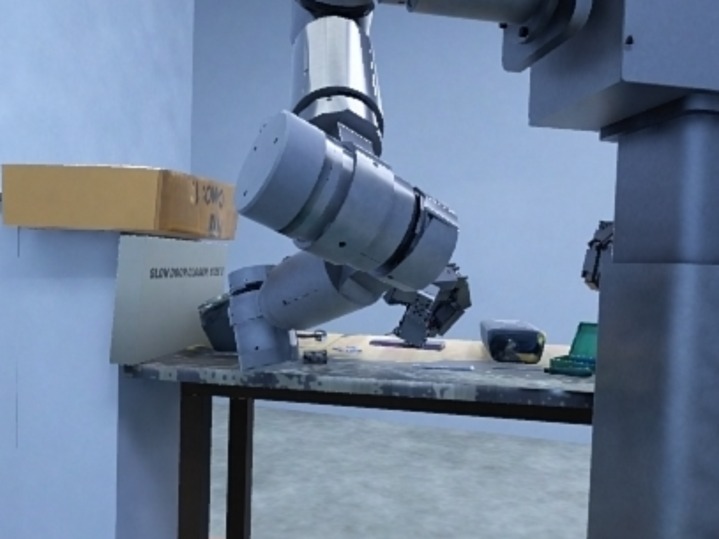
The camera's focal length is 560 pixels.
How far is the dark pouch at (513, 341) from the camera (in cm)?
95.1
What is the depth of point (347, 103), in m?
0.42
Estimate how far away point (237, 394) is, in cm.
91.8
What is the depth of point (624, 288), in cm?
61.7
